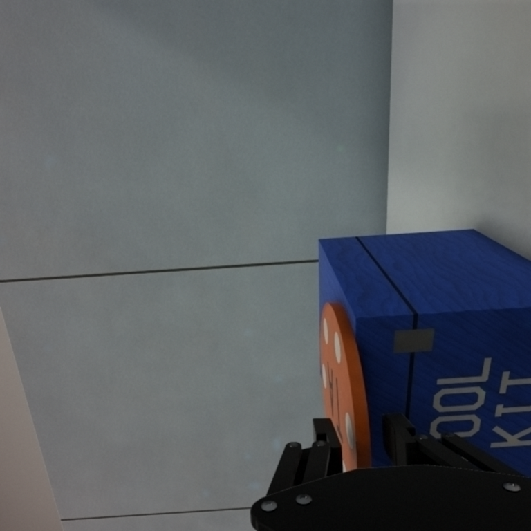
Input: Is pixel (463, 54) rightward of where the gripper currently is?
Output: Yes
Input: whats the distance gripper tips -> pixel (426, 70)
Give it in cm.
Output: 31.5 cm
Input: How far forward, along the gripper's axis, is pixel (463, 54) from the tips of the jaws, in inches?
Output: 4.5 in
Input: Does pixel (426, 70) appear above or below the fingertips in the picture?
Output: Above
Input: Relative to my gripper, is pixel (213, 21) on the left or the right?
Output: Left
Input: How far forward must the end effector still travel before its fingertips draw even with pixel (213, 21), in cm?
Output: 25.9 cm
